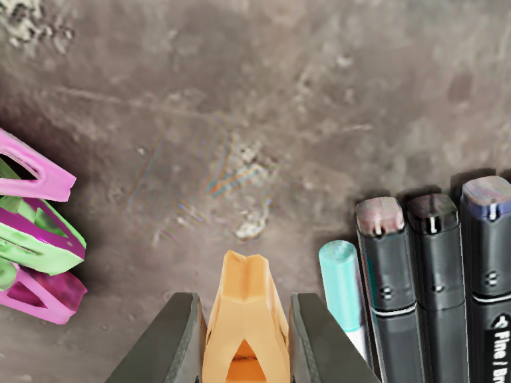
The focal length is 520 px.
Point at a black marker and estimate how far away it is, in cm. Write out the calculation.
Position in the image: (387, 262)
Opposite edges: (367, 294), (414, 288)
Apparent size = sqrt((414 - 367)^2 + (294 - 288)^2) = 47 px
True size: about 1.5 cm
Distance from the camera = focal length * true size / apparent size = 520 * 1.5 / 47 = 16.6 cm
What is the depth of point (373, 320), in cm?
17.6
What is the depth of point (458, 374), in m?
0.186
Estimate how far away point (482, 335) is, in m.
0.176
